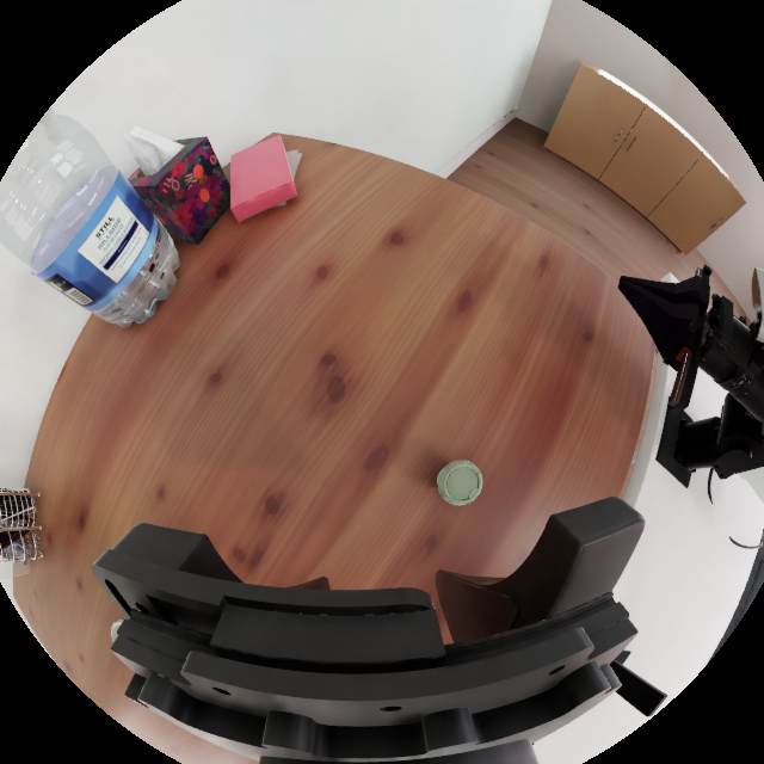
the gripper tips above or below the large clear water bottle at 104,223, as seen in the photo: Below
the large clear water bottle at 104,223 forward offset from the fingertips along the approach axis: 9 cm
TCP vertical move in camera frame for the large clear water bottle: Up
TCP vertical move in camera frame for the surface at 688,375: Up
